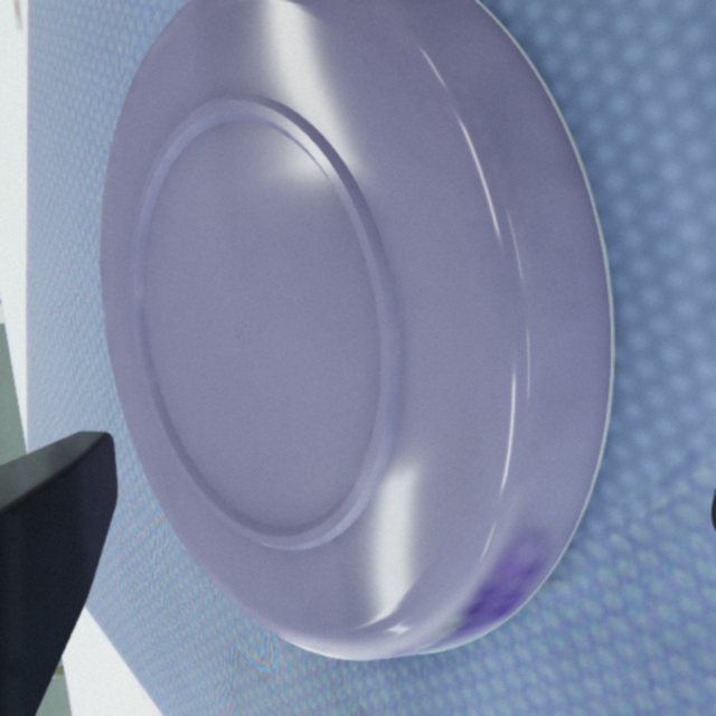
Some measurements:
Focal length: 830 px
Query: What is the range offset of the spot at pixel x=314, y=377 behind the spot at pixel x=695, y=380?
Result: Looks like 1.7 in.
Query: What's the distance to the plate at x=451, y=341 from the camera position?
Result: It's roughly 6.1 in from the lens.
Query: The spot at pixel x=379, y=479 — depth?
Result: About 6.9 in.
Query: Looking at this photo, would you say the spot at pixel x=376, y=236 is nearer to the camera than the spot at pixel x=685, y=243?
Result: no
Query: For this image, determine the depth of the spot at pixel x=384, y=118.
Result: Depth: 6.2 in.
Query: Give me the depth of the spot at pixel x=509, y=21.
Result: The camera is 6.3 in from the spot at pixel x=509, y=21.
